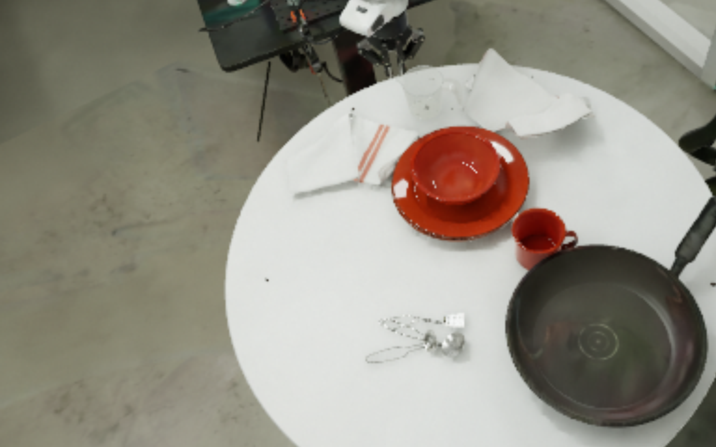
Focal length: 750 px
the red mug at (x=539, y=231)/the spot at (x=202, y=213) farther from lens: The spot at (x=202, y=213).
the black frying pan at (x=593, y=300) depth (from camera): 1.26 metres.
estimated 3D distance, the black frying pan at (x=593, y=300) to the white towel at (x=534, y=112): 0.41 metres.
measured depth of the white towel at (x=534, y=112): 1.45 metres.
